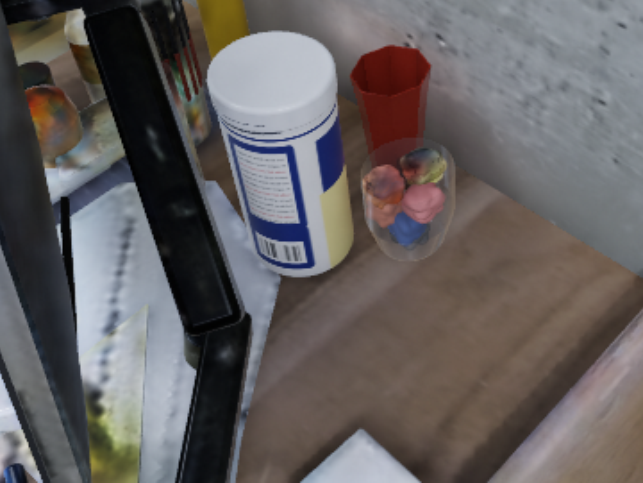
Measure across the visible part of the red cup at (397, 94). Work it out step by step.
Real span ≈ 7.1 cm
Edge pixels: (357, 104), (428, 87)
Span in pixels = √((428 - 357)² + (104 - 87)²) = 73 px
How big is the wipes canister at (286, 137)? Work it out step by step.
Real span ≈ 24.2 cm
Edge pixels: (260, 32), (321, 273)
Span in pixels = √((321 - 260)² + (273 - 32)²) = 249 px
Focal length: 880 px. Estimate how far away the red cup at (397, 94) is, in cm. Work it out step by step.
Depth = focal length · real span / span in pixels = 880 · 7.1 / 73 = 85.6 cm
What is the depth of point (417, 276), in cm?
86.2
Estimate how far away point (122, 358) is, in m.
0.813
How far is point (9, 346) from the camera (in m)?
0.488
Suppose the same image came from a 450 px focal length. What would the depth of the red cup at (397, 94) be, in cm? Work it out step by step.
Depth = focal length · real span / span in pixels = 450 · 7.1 / 73 = 43.8 cm
